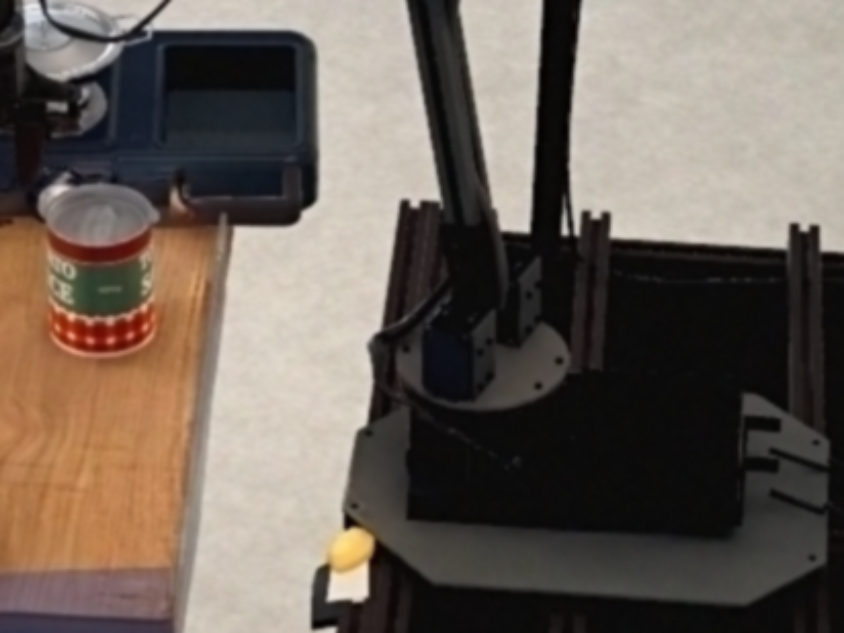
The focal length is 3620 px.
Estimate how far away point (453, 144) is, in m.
1.993
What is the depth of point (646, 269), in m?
2.400
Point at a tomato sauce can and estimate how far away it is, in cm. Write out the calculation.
Location: (85, 300)
Opposite edges: (49, 290), (153, 288)
Size in pixels = √((153 - 49)² + (290 - 288)²) = 104 px
Real size ≈ 6.3 cm
Distance = focal length · real size / size in pixels = 3620 · 6.3 / 104 = 219.3 cm
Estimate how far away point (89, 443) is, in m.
2.137
